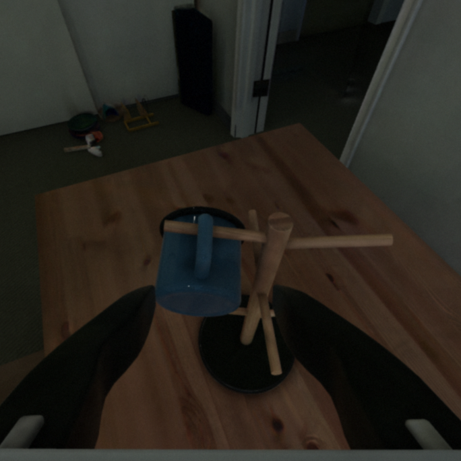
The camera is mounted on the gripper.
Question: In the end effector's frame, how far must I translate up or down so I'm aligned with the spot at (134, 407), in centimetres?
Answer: 27.9 centimeters down

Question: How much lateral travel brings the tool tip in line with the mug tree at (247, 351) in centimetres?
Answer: 6.7 centimeters to the right

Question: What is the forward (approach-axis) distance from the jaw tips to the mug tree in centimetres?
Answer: ~27.3 centimeters

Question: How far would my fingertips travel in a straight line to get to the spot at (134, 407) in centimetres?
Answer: ~37.8 centimeters

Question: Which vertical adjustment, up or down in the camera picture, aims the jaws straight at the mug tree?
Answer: down

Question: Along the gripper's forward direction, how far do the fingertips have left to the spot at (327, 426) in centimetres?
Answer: ~20.7 centimeters

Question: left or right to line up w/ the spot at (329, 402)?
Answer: right

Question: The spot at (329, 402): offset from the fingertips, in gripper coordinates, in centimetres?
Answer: 18.4 centimeters to the right, 26.9 centimeters down, 23.0 centimeters forward

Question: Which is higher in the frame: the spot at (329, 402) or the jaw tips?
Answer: the jaw tips

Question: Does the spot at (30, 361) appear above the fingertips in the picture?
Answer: no

